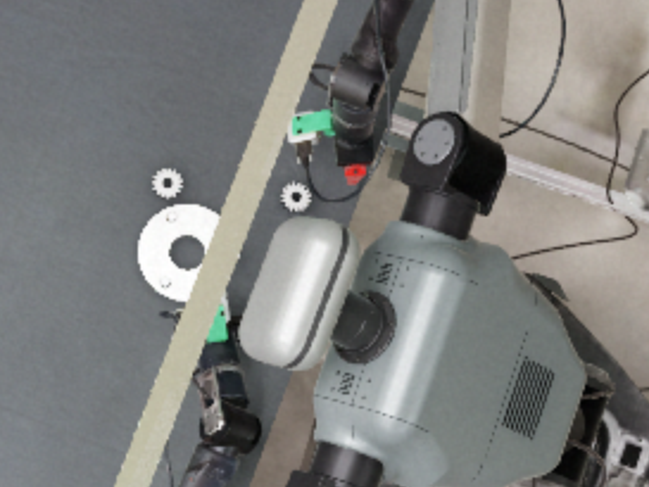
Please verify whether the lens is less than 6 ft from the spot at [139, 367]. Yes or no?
No
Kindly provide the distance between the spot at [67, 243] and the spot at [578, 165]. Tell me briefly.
Best guess: 4 ft.
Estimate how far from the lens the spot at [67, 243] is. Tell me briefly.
Approximately 12 ft.
